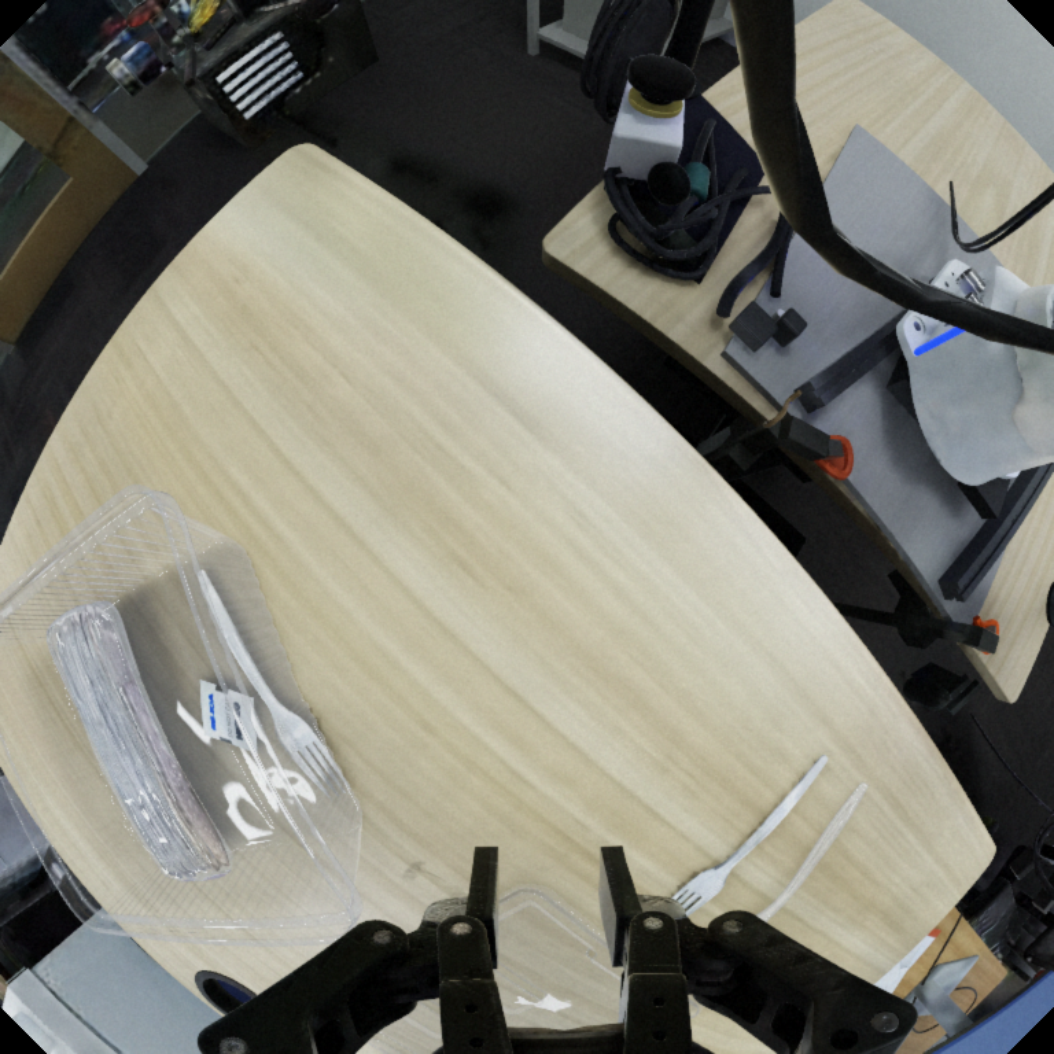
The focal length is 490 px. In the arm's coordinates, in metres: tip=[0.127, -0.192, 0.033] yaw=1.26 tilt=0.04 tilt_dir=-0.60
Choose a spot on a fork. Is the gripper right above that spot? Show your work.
Fork: at (710, 883)
Where the gripper would land: (542, 733)
Gap right in the image ≈ 0.113 m
Gap up in the image ≈ -0.121 m
Image right, in the arm's axes = (cos(yaw), sin(yaw)) = (cos(1.26), sin(1.26)) = (0.306, 0.952)
Image up, in the arm's axes = (-sin(yaw), cos(yaw)) = (-0.952, 0.306)
Move = gap right × image right + gap up × image up = 0.113 × (0.306, 0.952) + (-0.121) × (-0.952, 0.306) = (0.150, 0.071) m
Target = tip + move = (0.127, -0.192) + (0.150, 0.071) = (0.277, -0.121) m
Length of the move = √(0.150² + 0.071²) = 0.166 m
Lined up (within 0.02 m)? 0.166 ≥ 0.02, so no
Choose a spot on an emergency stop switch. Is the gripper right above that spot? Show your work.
Emergency stop switch: at (652, 137)
Where the gripper would land: (542, 733)
Gap right in the image ≈ 0.084 m
Gap up in the image ≈ 0.405 m
Image right, in the arm's axes = (cos(yaw), sin(yaw)) = (cos(1.26), sin(1.26)) = (0.306, 0.952)
Image up, in the arm's axes = (-sin(yaw), cos(yaw)) = (-0.952, 0.306)
Move = gap right × image right + gap up × image up = 0.084 × (0.306, 0.952) + 0.405 × (-0.952, 0.306) = (-0.360, 0.204) m
Target = tip + move = (0.127, -0.192) + (-0.360, 0.204) = (-0.233, 0.012) m
Length of the move = √((-0.360)² + 0.204²) = 0.414 m
Lined up (within 0.02 m)? 0.414 ≥ 0.02, so no
